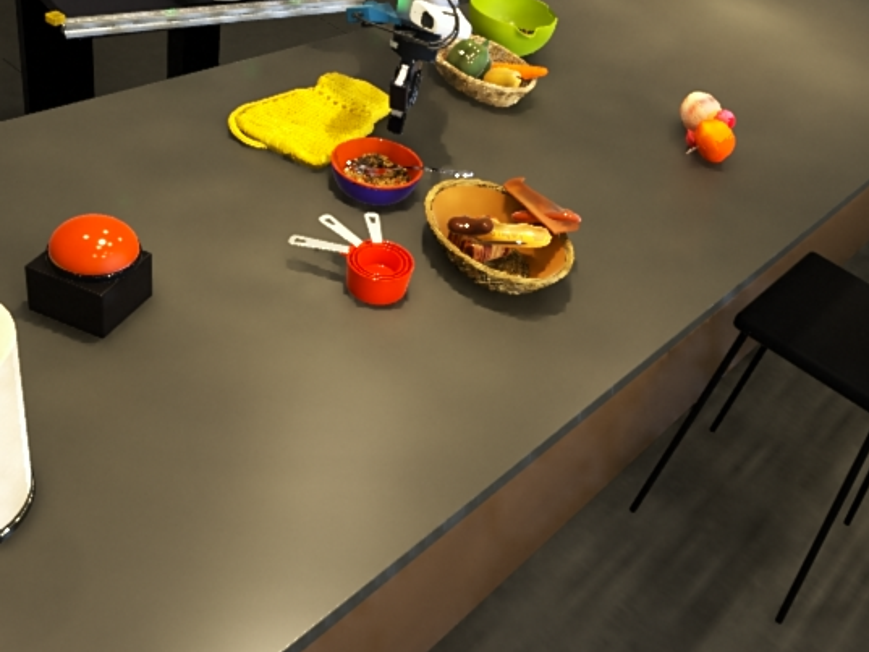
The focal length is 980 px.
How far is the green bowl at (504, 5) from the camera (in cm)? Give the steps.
Physical size ≈ 18.7 cm
Opposite edges: (471, 0), (548, 38)
Size in the image = √((548 - 471)² + (38 - 0)²) = 86 px
Depth = focal length · physical size / size in the image = 980 · 18.7 / 86 = 213.1 cm
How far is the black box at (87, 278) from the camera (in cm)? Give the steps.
Physical size ≈ 14.3 cm
Opposite edges: (48, 317), (134, 232)
Size in the image = √((134 - 48)² + (317 - 232)²) = 121 px
Depth = focal length · physical size / size in the image = 980 · 14.3 / 121 = 115.8 cm
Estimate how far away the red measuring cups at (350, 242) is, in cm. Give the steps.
Physical size ≈ 16.0 cm
Opposite edges: (320, 218), (406, 288)
Size in the image = √((406 - 320)² + (288 - 218)²) = 111 px
Depth = focal length · physical size / size in the image = 980 · 16.0 / 111 = 141.3 cm
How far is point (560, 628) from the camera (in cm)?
202.2
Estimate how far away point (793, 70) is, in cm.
235.5
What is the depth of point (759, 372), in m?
2.84
